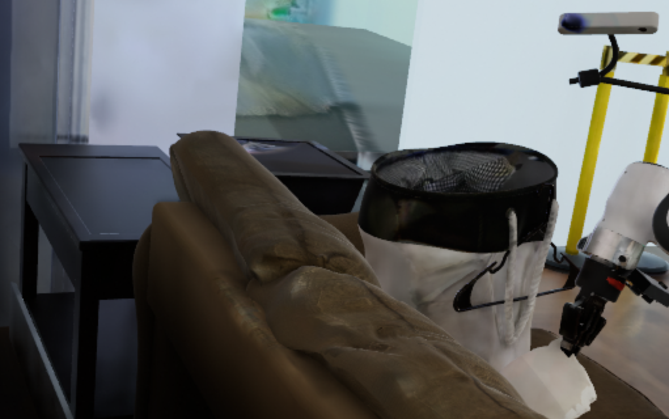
Q1. From where this photo was taken, how far away is the couch at [418, 362], in metres? Leave out the unit.
A1. 1.17

Q2. Which of these two is further from the camera: the spot at [352, 364], the spot at [338, 258]?
A2. spot at [338, 258]

Q3. distance the couch at [418, 362] and the spot at [286, 296]
Answer in metres. Leave out the unit.
A3. 0.28

